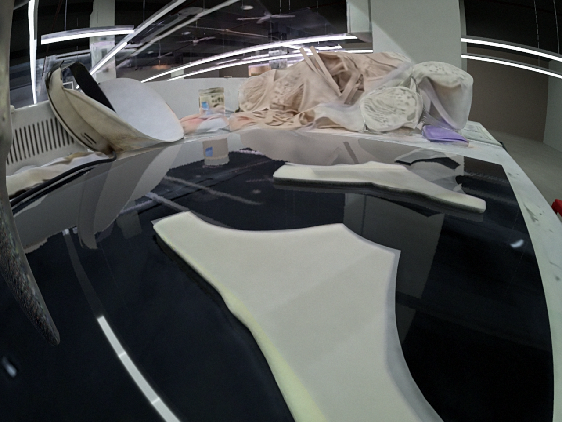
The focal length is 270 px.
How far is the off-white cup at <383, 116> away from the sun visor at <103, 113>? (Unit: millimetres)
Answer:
The real-world distance between the off-white cup at <383, 116> and the sun visor at <103, 113> is approximately 475mm.
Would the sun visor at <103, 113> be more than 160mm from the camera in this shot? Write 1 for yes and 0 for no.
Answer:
1
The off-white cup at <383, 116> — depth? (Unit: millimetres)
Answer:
Seen from the camera, the off-white cup at <383, 116> lies at a depth of 469mm.
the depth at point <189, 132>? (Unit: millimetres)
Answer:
Looking through the camera, point <189, 132> is about 478mm away.
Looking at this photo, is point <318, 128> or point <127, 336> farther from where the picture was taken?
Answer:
Between point <318, 128> and point <127, 336>, the one lying at greater depth is point <318, 128>.
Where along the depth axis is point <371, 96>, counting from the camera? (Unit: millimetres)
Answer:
The depth of point <371, 96> is 515mm.
